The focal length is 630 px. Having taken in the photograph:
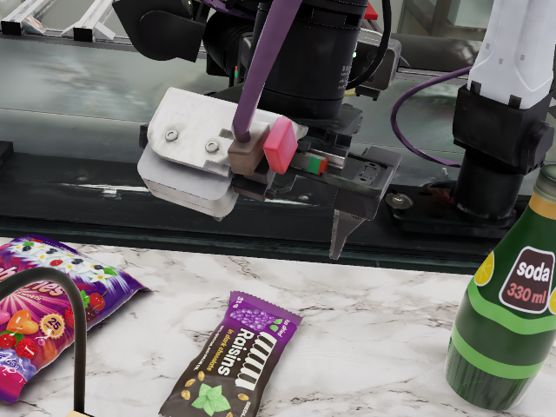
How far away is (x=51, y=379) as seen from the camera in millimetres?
452

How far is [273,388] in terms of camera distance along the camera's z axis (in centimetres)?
46.7

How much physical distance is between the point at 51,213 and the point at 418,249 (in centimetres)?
36.7

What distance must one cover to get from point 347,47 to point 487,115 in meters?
0.299

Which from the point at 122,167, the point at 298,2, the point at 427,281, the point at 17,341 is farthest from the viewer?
the point at 122,167

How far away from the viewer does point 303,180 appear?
0.738 m

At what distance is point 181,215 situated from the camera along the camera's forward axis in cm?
64.7

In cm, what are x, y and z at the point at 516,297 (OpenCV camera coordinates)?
(15.7, 5.9, 41.8)

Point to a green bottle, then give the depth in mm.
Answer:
[517,307], 419 mm

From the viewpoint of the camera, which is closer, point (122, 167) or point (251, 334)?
point (251, 334)

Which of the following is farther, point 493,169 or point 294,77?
point 493,169

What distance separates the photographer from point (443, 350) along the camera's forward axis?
522 mm

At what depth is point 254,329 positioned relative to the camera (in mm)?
499

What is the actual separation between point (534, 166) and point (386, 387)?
0.266m

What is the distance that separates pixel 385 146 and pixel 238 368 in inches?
18.44

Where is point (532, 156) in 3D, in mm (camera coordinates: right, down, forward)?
(236, -48, 587)

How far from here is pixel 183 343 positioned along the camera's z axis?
496 millimetres

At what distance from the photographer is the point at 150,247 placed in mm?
624
